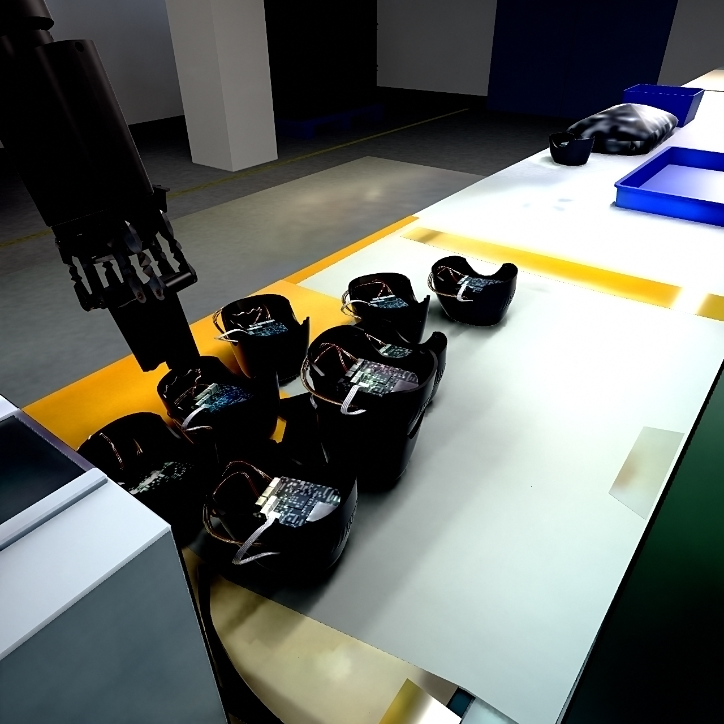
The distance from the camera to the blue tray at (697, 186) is 98.6 cm.
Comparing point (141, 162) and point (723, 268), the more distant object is point (723, 268).
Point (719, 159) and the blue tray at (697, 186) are 14.2 cm apart.
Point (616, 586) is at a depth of 32.8 cm.
